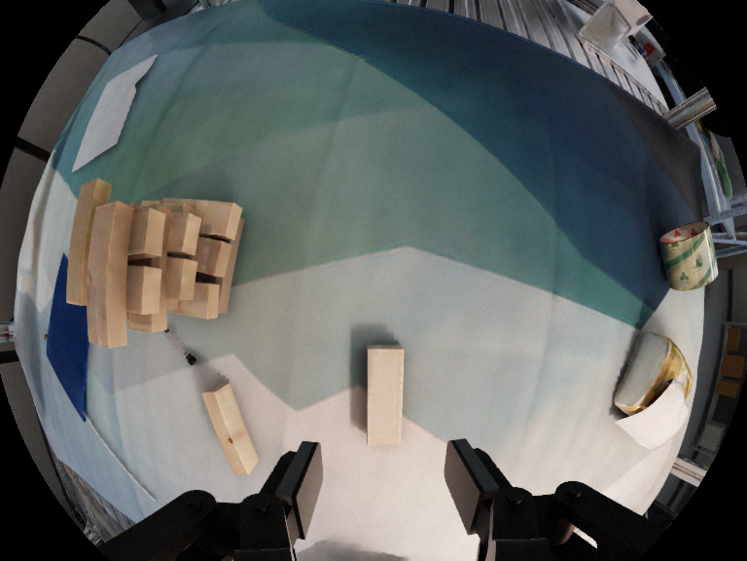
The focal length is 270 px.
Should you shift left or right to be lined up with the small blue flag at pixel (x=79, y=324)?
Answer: left
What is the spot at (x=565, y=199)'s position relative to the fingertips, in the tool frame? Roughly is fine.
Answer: right by 0.18 m; up by 0.16 m; forward by 0.10 m
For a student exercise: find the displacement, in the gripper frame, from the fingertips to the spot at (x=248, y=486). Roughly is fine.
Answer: left by 0.12 m; down by 0.12 m; forward by 0.10 m
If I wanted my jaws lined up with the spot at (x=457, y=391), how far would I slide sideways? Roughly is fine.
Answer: right by 0.06 m
